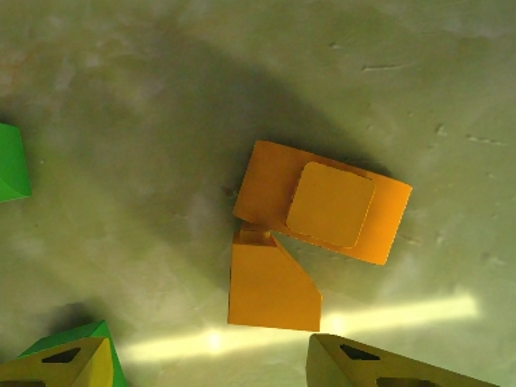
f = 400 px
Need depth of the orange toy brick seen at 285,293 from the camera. It's roughly 13.9 centimeters from the lens.
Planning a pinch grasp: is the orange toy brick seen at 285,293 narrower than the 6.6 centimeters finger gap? Yes.
